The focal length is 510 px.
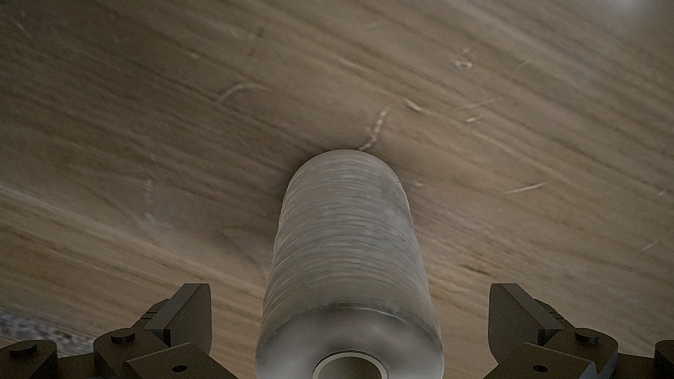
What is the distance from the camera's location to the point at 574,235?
0.763 feet

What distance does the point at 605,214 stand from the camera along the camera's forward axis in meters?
0.227

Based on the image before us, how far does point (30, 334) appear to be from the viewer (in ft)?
0.855

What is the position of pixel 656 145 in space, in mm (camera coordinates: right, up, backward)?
(134, 18, -212)

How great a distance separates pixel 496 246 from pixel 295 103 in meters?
0.114

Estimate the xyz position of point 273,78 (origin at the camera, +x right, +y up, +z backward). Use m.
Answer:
(-0.025, 0.043, -0.199)

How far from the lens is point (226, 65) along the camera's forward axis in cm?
19.6

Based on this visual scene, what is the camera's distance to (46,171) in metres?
0.217

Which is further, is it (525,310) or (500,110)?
(500,110)

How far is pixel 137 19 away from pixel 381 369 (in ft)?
0.493

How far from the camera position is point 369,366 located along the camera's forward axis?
5.81 inches

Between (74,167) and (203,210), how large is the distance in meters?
0.057

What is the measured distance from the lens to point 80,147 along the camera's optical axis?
0.212 m

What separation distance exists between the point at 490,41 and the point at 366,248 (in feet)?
0.329

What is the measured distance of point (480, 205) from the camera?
0.225m

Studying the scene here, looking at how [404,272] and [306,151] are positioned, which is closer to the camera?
[404,272]

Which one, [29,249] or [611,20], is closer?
[611,20]
